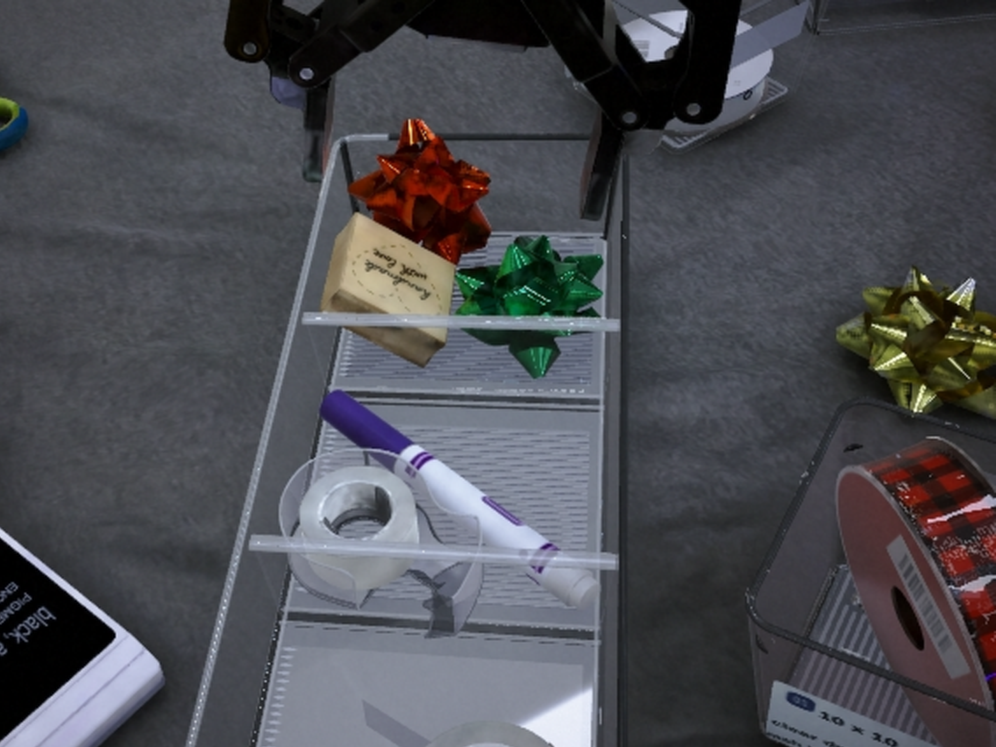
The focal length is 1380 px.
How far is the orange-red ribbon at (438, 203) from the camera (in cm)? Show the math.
True size: about 6.1 cm
Opposite edges: (378, 156), (487, 242)
Apparent size = sqrt((487 - 378)^2 + (242 - 156)^2) = 139 px
Distance from the camera = focal length * true size / apparent size = 1380 * 6.1 / 139 = 60.6 cm
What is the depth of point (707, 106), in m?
0.413
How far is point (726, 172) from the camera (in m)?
0.658
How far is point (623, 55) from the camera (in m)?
0.431
